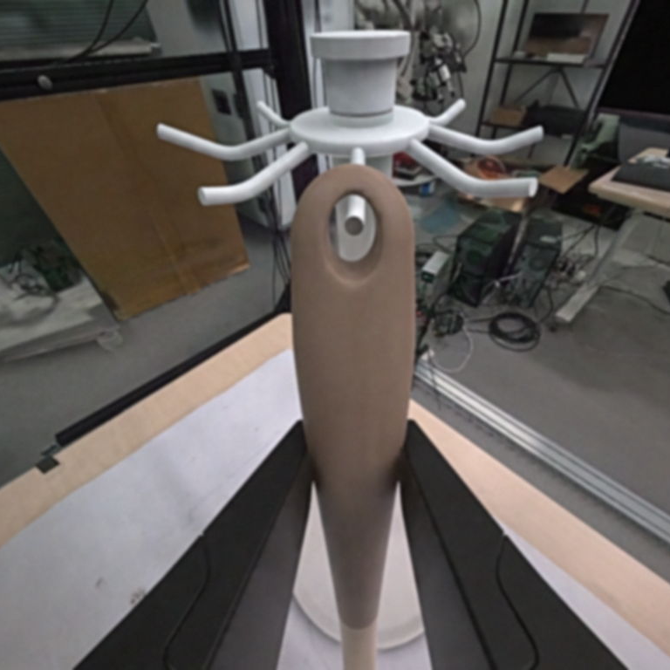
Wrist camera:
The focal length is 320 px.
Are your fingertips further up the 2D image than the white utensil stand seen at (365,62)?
No.
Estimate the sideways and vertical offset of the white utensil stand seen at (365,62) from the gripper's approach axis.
Right: 0.4 centimeters, then up: 8.4 centimeters.
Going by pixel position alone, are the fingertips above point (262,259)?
No.
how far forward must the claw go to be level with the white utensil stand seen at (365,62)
3.5 centimeters.
